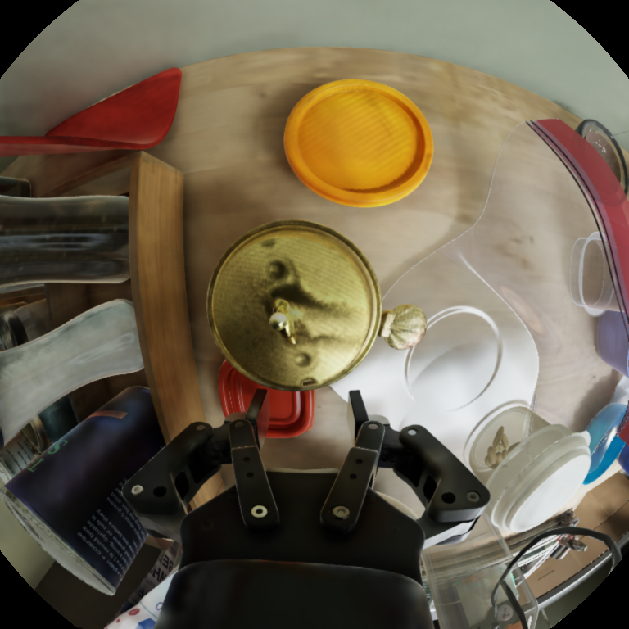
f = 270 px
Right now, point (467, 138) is 8.6 in from the gripper tips.
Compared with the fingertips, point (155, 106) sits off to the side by 4.7 in left.
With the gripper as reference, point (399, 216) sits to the right.
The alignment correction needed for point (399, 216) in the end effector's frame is 2.3 in right and 4.7 in up.
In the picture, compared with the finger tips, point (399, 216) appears higher.
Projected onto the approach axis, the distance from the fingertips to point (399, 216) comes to 0.6 in.
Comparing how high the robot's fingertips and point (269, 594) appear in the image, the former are higher.
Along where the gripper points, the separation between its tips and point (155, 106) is 0.7 in.
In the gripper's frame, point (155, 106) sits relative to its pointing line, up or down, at 8.6 in up.
